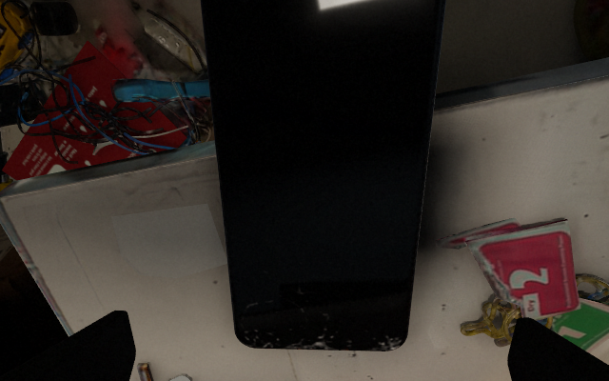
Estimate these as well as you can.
The yellow rubber bands at column 506, row 319: left or right of the hand? right
Would the pink wipe packet at column 548, row 262 remain out ahead of the end effector after it moves 10 cm forward? Write 1 for yes and 0 for no. 0
By how much, and which way, is the black phone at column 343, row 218 off to the side of the gripper? (in cm) 0.9 cm right
Give me the side offset to the pink wipe packet at column 548, row 262, measured from the fingertips. (in cm) 9.0 cm right
Along the tool's pointing axis, how far past the tip is the yellow rubber bands at column 506, row 319? (in cm) 7.4 cm
To get my fingers lined up with pixel column 398, row 39, which way and how far do I move sideways? (in cm) 2.3 cm right
How far sideways must you move the gripper to be aligned with pixel column 376, row 293? (in cm) 2.3 cm right
In this image, is pixel column 245, row 241 less than 3 cm from the tips of the fingers? Write 1 for yes and 0 for no. 0
